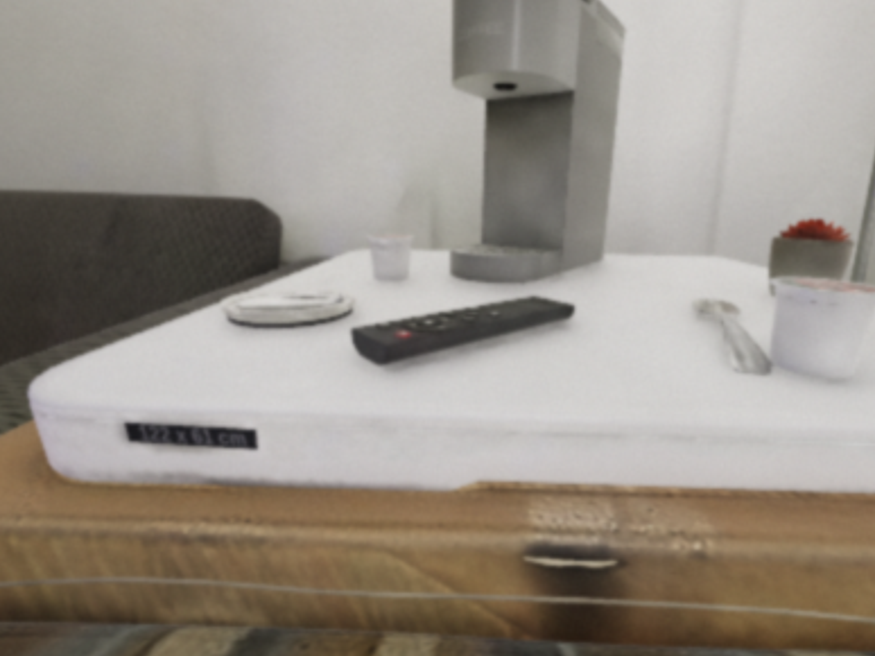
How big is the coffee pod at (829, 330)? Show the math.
True span ≈ 4.8 cm
Edge pixels: (829, 280), (829, 377)
Span in pixels = 377 - 280 = 97 px
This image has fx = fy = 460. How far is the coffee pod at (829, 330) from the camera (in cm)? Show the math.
Depth = focal length · true span / span in pixels = 460 · 4.8 / 97 = 22.8 cm
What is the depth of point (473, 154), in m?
0.908
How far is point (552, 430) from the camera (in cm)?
18.5
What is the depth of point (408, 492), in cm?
19.5
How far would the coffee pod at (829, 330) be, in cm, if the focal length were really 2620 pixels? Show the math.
Depth = focal length · true span / span in pixels = 2620 · 4.8 / 97 = 129.6 cm
